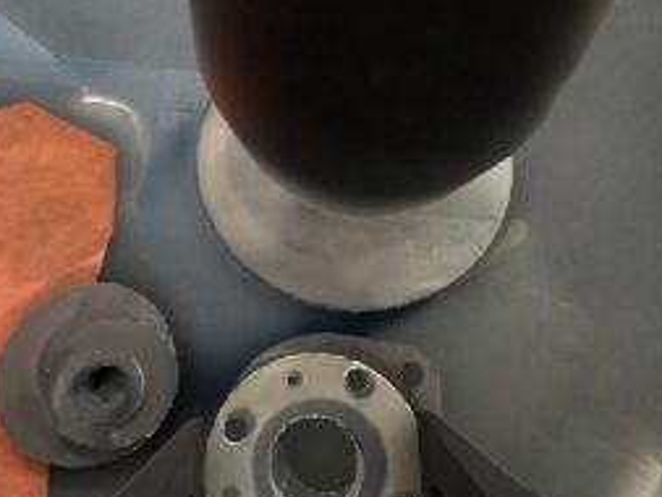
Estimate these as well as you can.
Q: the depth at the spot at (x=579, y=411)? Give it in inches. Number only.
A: 6.1
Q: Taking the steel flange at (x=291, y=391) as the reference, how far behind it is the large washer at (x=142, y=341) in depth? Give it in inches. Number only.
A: 1.4
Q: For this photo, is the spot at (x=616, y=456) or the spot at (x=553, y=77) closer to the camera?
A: spot at (x=553, y=77)
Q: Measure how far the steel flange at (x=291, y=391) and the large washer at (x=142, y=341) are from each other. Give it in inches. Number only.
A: 2.4
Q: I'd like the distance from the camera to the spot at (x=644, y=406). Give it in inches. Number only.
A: 6.2
